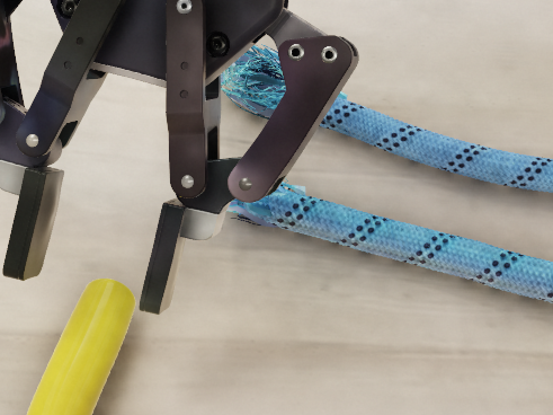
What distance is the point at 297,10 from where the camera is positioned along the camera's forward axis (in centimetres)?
64.9

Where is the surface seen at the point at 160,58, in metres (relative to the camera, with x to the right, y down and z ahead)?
(-0.037, -0.048, 0.464)

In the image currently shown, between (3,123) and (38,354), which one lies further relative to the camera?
(38,354)

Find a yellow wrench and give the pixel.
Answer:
(79, 390)

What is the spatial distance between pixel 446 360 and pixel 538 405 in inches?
1.43

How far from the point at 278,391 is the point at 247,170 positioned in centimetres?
9.3

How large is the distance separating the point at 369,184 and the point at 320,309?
2.67 inches

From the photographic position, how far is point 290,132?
18.08 inches

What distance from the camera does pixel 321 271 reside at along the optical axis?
0.55m

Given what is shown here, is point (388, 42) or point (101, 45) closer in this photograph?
point (101, 45)

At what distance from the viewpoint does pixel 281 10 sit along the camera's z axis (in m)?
0.46

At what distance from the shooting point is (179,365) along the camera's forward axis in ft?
1.70

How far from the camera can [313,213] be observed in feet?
1.81

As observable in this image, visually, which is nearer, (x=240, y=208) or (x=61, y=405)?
(x=61, y=405)

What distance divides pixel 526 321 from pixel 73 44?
20.2 centimetres

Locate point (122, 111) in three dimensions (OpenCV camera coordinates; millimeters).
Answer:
(-64, -40, 598)

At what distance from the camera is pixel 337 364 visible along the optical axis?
0.52m

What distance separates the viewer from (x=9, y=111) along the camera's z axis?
0.48 m
